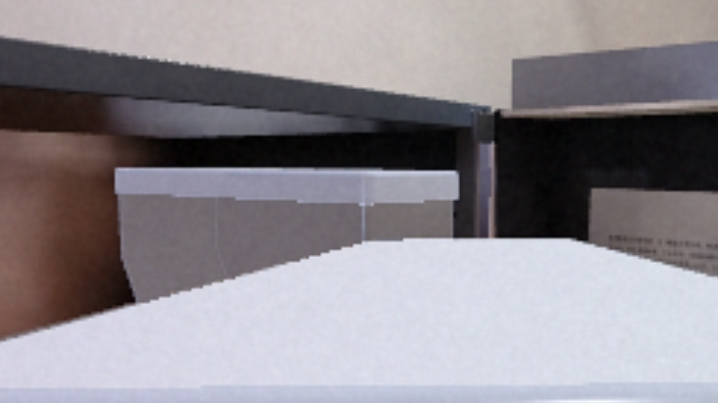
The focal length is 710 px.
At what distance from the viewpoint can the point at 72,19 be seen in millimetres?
817

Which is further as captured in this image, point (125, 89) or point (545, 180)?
point (545, 180)

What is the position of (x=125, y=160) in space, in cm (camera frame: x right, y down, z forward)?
(-17.0, -3.0, 57.0)

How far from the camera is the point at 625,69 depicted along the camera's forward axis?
37.71 inches

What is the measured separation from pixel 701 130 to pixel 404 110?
153 mm

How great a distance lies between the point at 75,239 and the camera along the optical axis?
544mm

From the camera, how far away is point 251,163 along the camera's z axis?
537 mm

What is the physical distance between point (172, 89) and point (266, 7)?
774 millimetres

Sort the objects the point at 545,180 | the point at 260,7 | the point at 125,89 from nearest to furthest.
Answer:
the point at 125,89 → the point at 545,180 → the point at 260,7

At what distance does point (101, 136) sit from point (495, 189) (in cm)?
30.4

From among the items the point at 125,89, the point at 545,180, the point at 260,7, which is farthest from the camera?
the point at 260,7

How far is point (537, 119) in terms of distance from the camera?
1.371 ft

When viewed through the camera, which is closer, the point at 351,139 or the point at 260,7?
the point at 351,139

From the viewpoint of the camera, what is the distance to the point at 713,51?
2.866 ft

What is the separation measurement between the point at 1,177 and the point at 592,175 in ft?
1.243

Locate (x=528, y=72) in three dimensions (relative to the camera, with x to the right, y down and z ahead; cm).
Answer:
(26.1, -19.7, 106.5)

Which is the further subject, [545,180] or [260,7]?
[260,7]

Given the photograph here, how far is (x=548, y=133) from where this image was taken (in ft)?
1.381

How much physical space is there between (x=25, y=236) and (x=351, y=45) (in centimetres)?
68.4

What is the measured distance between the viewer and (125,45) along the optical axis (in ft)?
2.817

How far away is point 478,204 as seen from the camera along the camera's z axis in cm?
39.8

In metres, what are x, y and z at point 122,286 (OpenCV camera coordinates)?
(-0.173, 0.065, 0.571)

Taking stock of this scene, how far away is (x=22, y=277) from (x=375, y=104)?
0.309m
